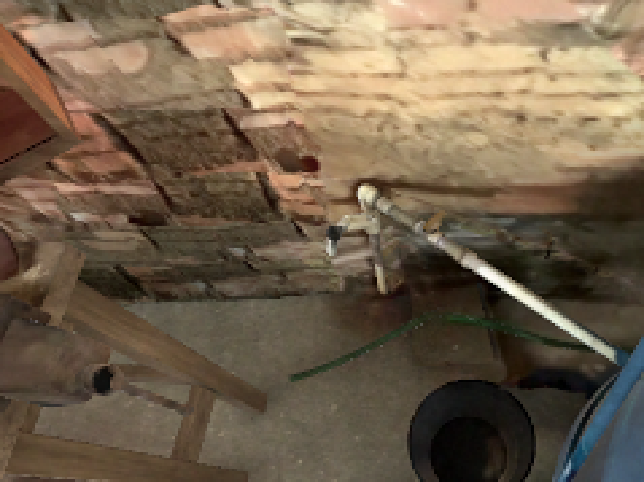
The image puts point (195, 313) at a depth of 1433 mm.
Between the black bucket at (489, 429) and the blue bar at (607, 410), the object deeper in the scene is the black bucket.
The z-distance from the camera to point (322, 44) is 758 mm.
Seen from the camera, point (359, 440) lies at a depth of 1136 mm.
The reddish brown wooden box at (9, 152) and the white water pipe at (553, 313) sit about 755 mm from each other.
The depth of the white water pipe at (553, 313) is 740 mm.
Between point (545, 362) and the reddish brown wooden box at (9, 152), the lens is nearest to the reddish brown wooden box at (9, 152).
